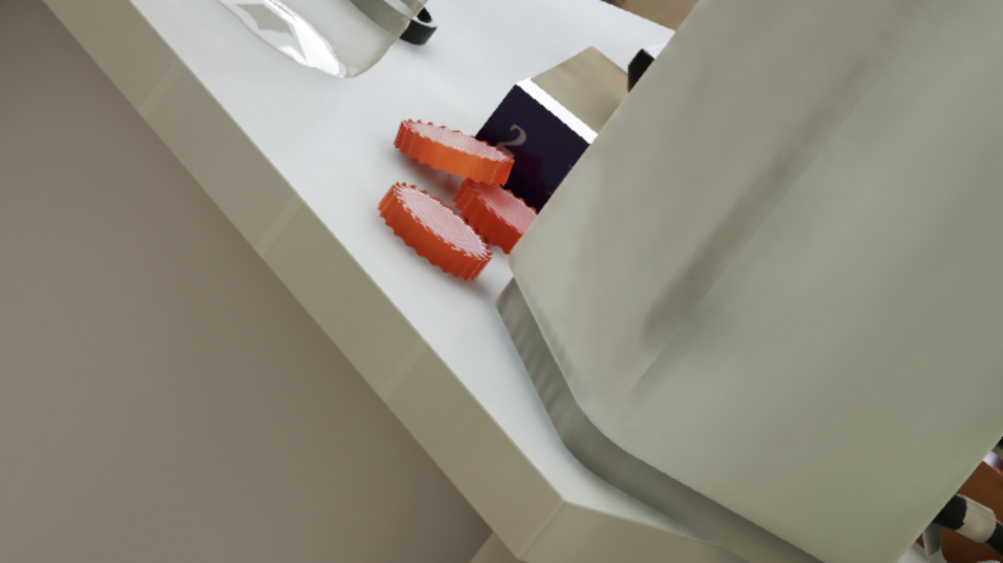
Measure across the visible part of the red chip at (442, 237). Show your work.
Actual size ≈ 3.2 cm
Edges: (385, 193), (483, 268)
Apparent size = √((483 − 385)² + (268 − 193)²) = 123 px
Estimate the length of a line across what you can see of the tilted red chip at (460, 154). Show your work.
Actual size ≈ 3.2 cm
Edges: (398, 133), (509, 172)
Apparent size = √((509 − 398)² + (172 − 133)²) = 118 px
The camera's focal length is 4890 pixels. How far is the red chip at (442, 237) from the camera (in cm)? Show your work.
Distance = focal length × actual size ÷ apparent size = 4890 × 3.2 ÷ 123 = 127.2 cm
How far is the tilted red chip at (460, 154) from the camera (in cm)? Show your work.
Distance = focal length × actual size ÷ apparent size = 4890 × 3.2 ÷ 118 = 132.6 cm
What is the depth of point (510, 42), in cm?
151.6
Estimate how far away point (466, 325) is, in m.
1.237
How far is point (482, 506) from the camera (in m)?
1.184
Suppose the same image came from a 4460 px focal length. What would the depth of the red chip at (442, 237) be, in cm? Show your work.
Distance = focal length × actual size ÷ apparent size = 4460 × 3.2 ÷ 123 = 116.0 cm
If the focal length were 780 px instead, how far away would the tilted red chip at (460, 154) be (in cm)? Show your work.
Distance = focal length × actual size ÷ apparent size = 780 × 3.2 ÷ 118 = 21.2 cm
